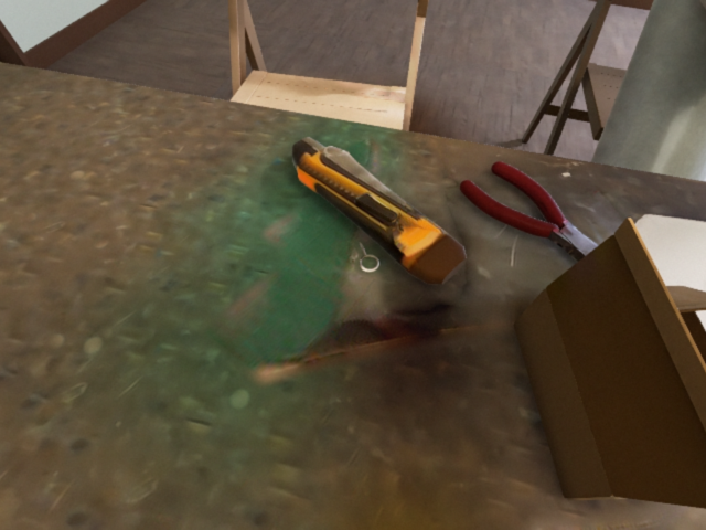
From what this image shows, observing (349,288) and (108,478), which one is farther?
(349,288)

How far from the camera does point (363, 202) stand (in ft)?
0.785

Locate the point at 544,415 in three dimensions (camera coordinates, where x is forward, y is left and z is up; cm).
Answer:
(18.4, -9.8, -7.7)

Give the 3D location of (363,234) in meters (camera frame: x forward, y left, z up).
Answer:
(0.254, -0.008, 0.021)

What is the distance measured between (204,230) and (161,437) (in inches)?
5.15

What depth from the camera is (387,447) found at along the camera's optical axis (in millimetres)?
181

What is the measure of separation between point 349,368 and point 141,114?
0.289 metres

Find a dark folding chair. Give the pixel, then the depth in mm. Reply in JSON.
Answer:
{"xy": [598, 103], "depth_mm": 876}

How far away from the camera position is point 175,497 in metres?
0.169

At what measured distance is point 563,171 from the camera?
29.2cm

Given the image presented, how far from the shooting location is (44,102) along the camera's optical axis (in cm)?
33.2

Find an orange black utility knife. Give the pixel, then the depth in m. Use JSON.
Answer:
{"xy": [370, 202], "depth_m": 0.239}

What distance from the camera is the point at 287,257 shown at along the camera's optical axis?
0.243m

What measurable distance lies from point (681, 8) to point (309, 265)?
0.699m

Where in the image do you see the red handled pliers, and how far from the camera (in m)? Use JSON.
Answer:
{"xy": [575, 240], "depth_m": 0.240}

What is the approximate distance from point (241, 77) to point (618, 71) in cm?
101.7

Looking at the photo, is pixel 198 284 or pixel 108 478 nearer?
pixel 108 478

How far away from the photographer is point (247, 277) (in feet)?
0.767

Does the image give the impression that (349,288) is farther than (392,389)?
Yes

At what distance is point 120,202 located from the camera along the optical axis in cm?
26.8
